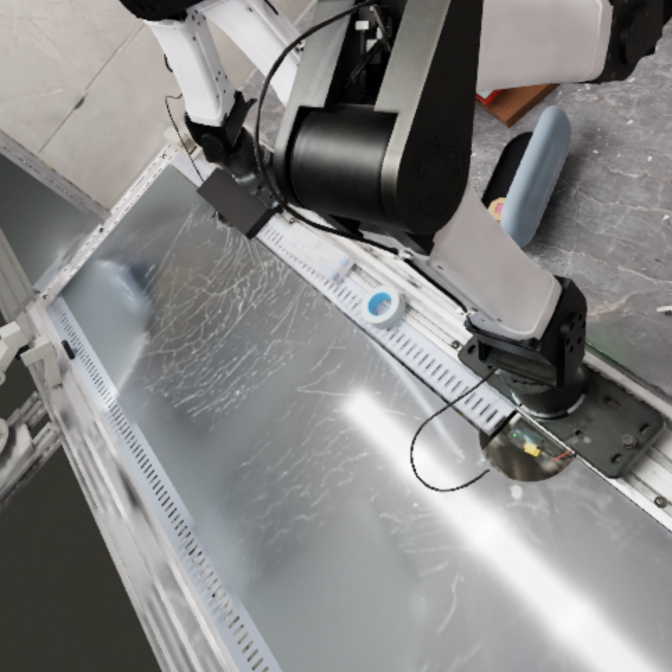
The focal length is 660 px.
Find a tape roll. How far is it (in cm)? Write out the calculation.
Position in the image: (377, 320)
Edges: (368, 293), (397, 322)
Apparent size = √((397 - 368)² + (322 - 293)²) = 41 px
Physical size ≈ 5.3 cm
Depth = focal length · physical size / apparent size = 660 · 5.3 / 41 = 85.3 cm
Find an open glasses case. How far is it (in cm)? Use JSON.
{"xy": [525, 177], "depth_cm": 69.8}
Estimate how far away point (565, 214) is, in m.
0.742
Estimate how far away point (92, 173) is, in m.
1.256
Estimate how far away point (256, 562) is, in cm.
76.6
